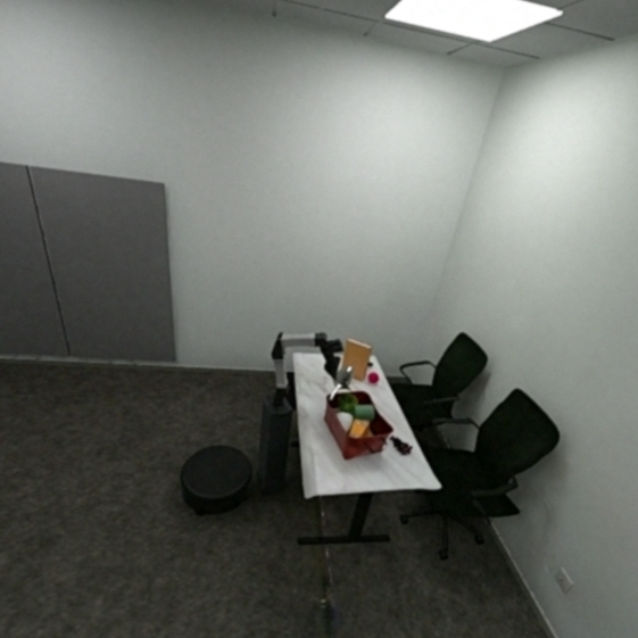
Relative to the camera, the surface at (355, 431) sits at a depth of 1.9 meters.
Measured from the camera, the dark red basket at (378, 428) is 2.0 meters away.
Of the book box at (358, 349) and the surface at (171, 568), the one farther from the camera is the book box at (358, 349).
Looking through the camera, the surface at (263, 215) is about 3.1 meters away.
Between the surface at (140, 428) and the surface at (71, 579), the greater distance from the camera belongs to the surface at (140, 428).
The distance from the book box at (358, 349) to the dark red basket at (378, 428) is 0.6 meters.
